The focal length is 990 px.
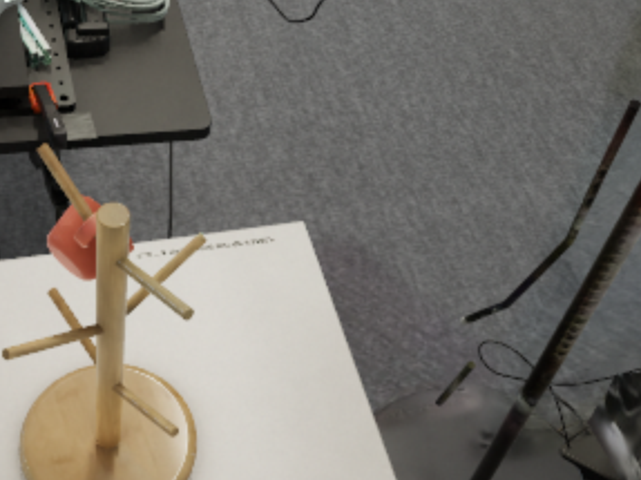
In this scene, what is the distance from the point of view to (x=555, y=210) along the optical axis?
2.240 metres

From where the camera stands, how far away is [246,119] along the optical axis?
224.8cm

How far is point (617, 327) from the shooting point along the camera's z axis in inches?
81.41

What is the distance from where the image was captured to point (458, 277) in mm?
2074

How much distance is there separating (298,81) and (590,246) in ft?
2.536

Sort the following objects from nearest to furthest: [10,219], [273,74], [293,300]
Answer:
[293,300] → [10,219] → [273,74]

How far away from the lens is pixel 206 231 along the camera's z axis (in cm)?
203.2

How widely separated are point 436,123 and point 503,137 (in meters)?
0.163

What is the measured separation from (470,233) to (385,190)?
8.14 inches

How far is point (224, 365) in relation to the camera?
1.002 metres

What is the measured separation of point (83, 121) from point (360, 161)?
45.30 inches

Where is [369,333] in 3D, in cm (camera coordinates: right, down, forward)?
(9.6, 18.5, 194.8)

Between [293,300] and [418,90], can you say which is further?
[418,90]

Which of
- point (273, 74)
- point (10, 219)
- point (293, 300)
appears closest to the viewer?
point (293, 300)

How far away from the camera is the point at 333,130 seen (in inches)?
89.53

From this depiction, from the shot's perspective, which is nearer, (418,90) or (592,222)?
(592,222)

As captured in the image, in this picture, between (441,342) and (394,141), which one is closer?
(441,342)

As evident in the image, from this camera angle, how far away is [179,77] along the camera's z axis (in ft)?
3.986

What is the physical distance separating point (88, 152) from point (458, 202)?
0.819 metres

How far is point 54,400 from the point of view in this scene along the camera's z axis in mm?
928

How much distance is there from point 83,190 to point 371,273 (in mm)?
623

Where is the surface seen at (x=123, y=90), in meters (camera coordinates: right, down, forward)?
(-0.237, -0.181, 1.183)

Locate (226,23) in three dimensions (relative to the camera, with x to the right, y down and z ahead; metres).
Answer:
(-0.232, -0.536, 2.437)
